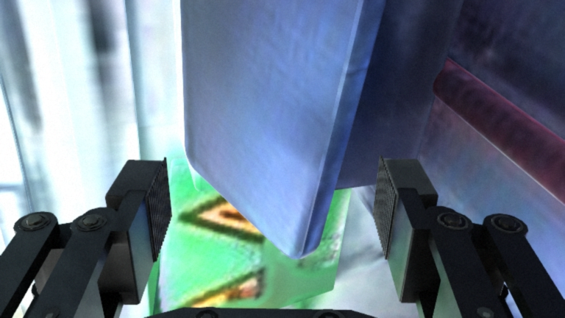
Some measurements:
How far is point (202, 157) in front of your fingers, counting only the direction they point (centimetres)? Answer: 7.1
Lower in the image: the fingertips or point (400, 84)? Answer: the fingertips
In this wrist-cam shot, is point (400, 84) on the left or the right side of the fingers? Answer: right
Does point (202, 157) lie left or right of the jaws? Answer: left
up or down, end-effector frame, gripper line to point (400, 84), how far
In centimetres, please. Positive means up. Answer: +1.1
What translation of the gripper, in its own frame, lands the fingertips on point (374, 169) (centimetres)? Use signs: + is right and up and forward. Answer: (+3.4, -2.1, +4.6)
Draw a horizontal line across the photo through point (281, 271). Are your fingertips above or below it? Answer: above
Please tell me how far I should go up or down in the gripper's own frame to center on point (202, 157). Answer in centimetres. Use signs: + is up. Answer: -3.0
